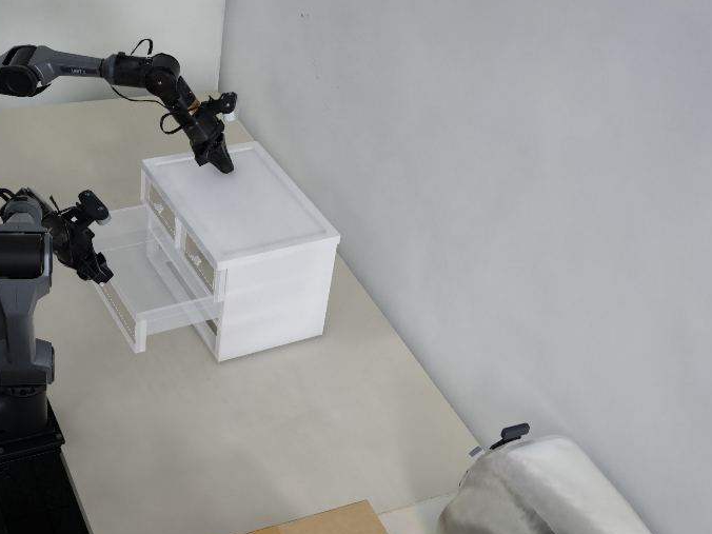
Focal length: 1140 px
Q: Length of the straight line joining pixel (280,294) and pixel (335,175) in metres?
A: 0.40 meters
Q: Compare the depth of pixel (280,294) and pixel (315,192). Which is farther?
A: pixel (315,192)
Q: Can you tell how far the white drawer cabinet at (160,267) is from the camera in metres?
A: 2.17 meters
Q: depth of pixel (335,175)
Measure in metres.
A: 2.39 meters
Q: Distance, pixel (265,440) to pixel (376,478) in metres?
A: 0.20 meters
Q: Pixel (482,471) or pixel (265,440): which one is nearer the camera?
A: pixel (482,471)
